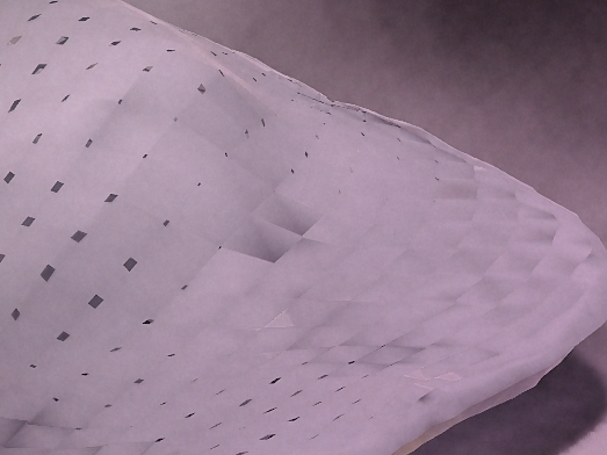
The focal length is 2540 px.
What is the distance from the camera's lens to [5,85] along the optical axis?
21.38 inches

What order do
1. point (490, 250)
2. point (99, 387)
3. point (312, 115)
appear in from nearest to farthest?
point (99, 387), point (490, 250), point (312, 115)

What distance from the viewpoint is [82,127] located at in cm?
53.3

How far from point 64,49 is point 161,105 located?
0.089ft

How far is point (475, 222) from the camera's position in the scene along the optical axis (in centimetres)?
54.2

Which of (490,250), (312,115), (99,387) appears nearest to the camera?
(99,387)

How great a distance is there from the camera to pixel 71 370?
50.3 cm

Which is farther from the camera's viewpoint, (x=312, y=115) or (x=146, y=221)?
(x=312, y=115)

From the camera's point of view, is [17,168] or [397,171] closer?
[17,168]

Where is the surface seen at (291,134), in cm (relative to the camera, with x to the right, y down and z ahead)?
(-0.3, -2.1, 56.4)

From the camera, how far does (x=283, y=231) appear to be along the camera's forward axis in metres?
0.541

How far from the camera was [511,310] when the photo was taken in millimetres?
525

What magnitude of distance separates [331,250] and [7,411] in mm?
87

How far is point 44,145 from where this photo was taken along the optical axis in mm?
530

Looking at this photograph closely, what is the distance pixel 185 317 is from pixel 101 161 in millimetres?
38

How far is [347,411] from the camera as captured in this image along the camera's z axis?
484 mm

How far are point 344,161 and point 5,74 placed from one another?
0.253 ft

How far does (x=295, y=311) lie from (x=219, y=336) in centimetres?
1.8

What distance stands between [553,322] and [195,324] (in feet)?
0.241

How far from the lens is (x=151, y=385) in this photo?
50.5 cm

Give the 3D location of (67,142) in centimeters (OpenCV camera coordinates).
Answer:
(-4.9, -1.8, 53.1)

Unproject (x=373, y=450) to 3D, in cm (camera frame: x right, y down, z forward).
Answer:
(1.3, 4.2, 47.5)
